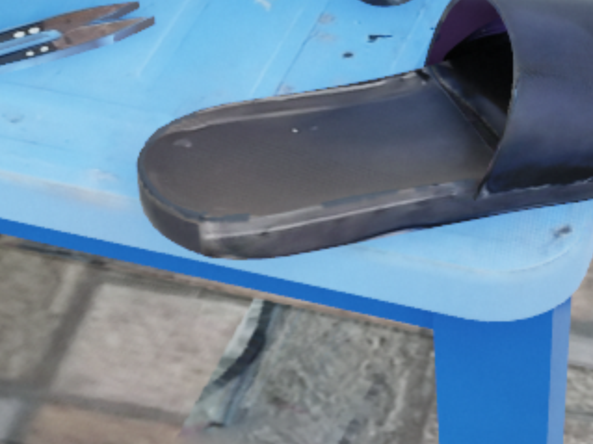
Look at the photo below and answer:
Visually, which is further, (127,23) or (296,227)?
(127,23)

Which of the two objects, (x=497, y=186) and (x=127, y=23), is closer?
(x=497, y=186)

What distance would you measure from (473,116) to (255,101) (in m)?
0.10

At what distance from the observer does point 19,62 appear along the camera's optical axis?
1.10 meters

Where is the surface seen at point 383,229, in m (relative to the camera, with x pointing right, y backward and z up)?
(0.037, -0.994, -0.003)

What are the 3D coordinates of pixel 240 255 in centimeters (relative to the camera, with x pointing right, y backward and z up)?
(-2.3, -98.8, -1.4)

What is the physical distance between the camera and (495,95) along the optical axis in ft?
3.44

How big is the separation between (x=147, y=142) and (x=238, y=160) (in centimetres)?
4.1

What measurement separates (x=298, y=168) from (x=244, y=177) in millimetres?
24

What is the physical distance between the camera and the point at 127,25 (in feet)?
3.68

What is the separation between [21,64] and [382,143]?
0.19 m

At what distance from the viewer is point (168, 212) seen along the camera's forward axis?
987 millimetres

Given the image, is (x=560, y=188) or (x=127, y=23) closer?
(x=560, y=188)

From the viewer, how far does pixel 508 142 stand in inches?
38.45

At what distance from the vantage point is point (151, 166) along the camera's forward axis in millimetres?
1008

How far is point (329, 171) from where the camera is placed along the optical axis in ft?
3.29

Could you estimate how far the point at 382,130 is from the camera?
1.03 metres

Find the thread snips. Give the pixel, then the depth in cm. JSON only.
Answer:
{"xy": [30, 39], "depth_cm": 112.0}
